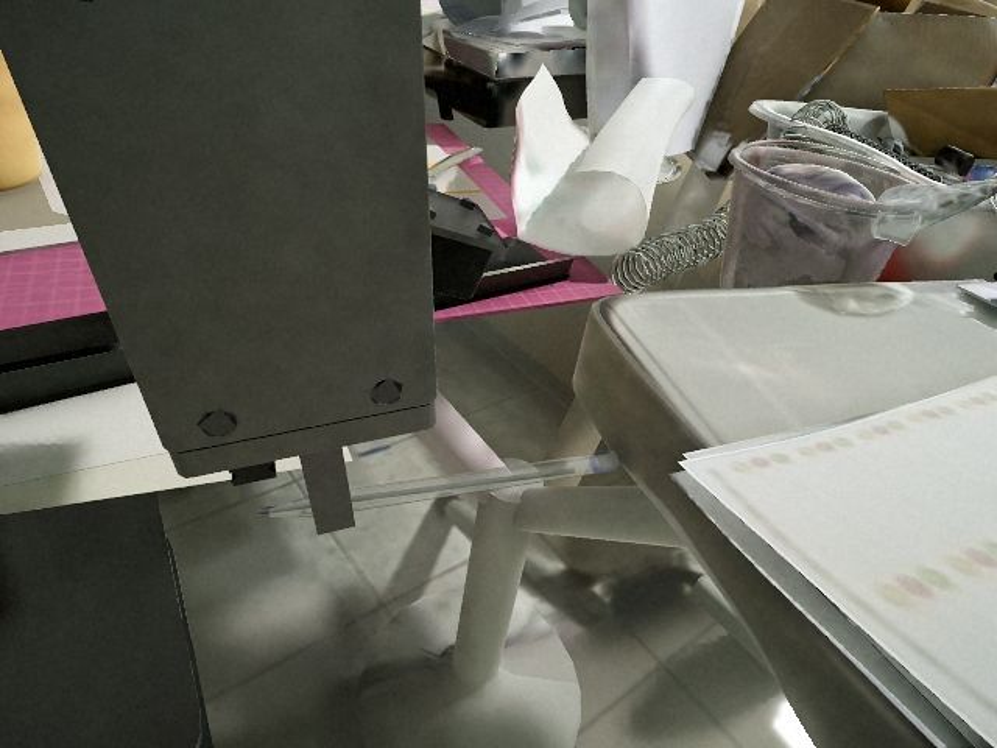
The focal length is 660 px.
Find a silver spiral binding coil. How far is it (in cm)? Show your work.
Pixel: (717, 214)
Edges: (667, 232), (685, 271)
Size in pixels = √((685 - 667)² + (271 - 232)²) = 43 px
Real size ≈ 2.6 cm
Distance = focal length · real size / size in pixels = 660 · 2.6 / 43 = 39.9 cm
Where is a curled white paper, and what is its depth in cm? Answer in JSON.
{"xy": [584, 195], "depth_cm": 48.0}
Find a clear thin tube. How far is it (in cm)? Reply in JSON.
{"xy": [578, 465], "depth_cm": 25.4}
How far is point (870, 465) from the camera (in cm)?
21.2
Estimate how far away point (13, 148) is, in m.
0.367
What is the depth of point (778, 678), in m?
0.199
